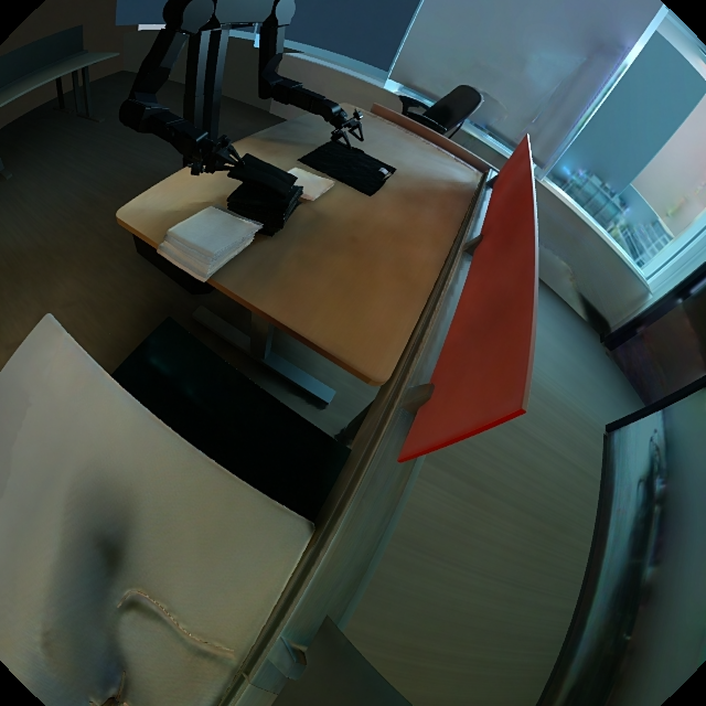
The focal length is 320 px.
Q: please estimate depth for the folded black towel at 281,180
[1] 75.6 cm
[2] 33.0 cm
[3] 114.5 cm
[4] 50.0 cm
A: [1] 75.6 cm
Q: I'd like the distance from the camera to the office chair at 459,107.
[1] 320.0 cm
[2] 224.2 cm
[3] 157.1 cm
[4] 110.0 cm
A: [3] 157.1 cm
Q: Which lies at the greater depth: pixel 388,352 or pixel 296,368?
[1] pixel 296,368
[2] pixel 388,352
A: [1] pixel 296,368
